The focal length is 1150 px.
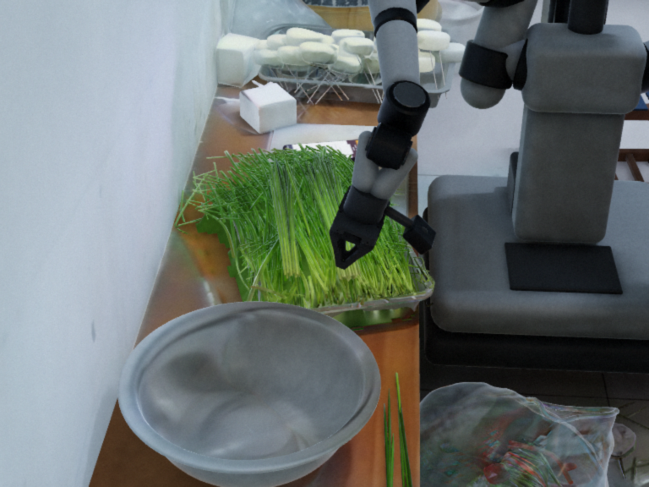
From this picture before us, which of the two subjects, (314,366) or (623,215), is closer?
(314,366)

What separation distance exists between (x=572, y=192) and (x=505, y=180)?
31.1 centimetres

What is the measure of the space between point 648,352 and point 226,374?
825 millimetres

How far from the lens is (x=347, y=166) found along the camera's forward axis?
81.10 inches

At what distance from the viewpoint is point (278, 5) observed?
2.665 metres

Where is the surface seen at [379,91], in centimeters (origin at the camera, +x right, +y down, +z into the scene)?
(11.3, -31.4, 238.9)

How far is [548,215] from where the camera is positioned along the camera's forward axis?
2.110 meters

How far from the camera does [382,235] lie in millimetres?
1884

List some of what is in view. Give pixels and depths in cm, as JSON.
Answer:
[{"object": "single green chive stalk", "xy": [404, 472], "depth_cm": 151.1}, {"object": "skewered white food", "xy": [433, 30], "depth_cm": 249.2}, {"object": "white box", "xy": [268, 111], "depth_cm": 228.2}, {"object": "steel bowl", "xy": [221, 372], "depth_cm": 165.9}]

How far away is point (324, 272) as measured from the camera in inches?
69.74

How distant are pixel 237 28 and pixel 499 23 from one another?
2.855ft

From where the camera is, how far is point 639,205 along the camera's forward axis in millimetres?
2301

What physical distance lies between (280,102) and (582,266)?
26.40 inches

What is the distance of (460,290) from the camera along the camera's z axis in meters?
2.055

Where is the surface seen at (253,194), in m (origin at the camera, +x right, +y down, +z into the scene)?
(-0.121, -0.084, 1.982)

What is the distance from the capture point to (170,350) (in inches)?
63.30

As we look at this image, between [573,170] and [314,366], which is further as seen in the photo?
[573,170]

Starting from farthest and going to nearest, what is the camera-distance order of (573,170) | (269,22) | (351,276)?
1. (269,22)
2. (573,170)
3. (351,276)
